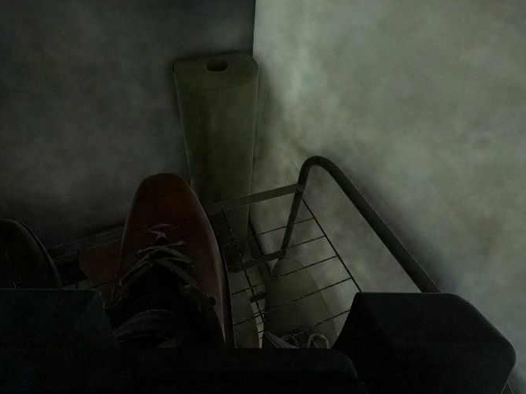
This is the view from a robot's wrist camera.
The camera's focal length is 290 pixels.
**Question:** Which of these is nearer to the robot's fingertips: the shoe rack at <400, 254> or the rolled mat at <228, 163>?
**Answer:** Of the shoe rack at <400, 254> and the rolled mat at <228, 163>, the one with less distance to the fingertips is the shoe rack.

**Question:** distance gripper fingertips→the point at <474, 104>? I need it in inches.
**Answer:** Measured from the fingertips, the point at <474, 104> is 8.1 in away.

**Question:** The point at <346, 158>: how far in front of the fingers, along the direction the hand points? I need it in inches.
**Answer:** To be level with the point at <346, 158>, the gripper must still advance 8.0 in.

**Question:** how far is the hand from the point at <49, 53> at the finger tips
I need it in inches.
**Answer:** Measured at the fingertips, my distance to the point at <49, 53> is 17.5 in.

